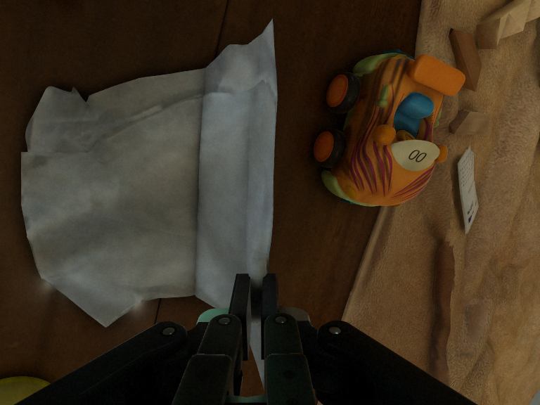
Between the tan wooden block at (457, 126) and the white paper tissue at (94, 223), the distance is 30.8 cm.
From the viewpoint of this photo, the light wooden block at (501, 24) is 28.2 cm away.
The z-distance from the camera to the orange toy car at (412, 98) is 22.7 cm.
